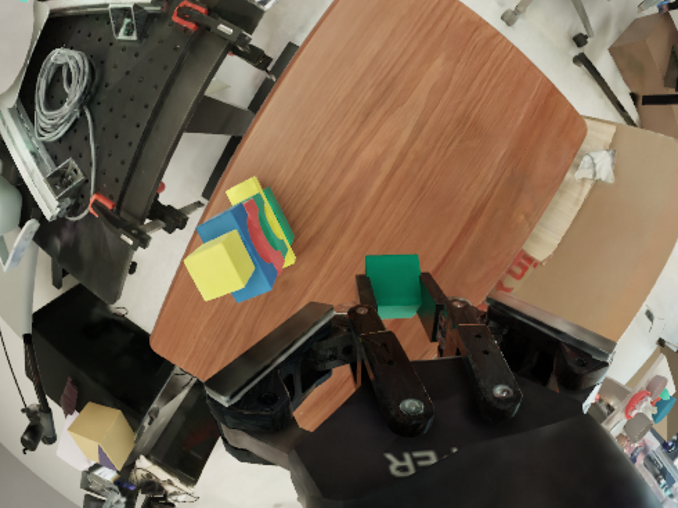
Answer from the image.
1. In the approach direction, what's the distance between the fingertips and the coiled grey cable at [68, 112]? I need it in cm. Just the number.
16
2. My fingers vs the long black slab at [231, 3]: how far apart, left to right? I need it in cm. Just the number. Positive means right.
-15
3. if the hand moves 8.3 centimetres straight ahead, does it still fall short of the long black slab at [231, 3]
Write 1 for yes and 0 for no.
1
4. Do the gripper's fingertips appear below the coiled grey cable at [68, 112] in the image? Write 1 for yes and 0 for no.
1
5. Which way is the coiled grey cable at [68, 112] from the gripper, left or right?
left
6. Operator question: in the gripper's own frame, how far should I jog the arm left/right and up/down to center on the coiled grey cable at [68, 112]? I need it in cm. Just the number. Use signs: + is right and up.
[-37, 15]
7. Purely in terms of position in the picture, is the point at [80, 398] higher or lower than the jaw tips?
lower
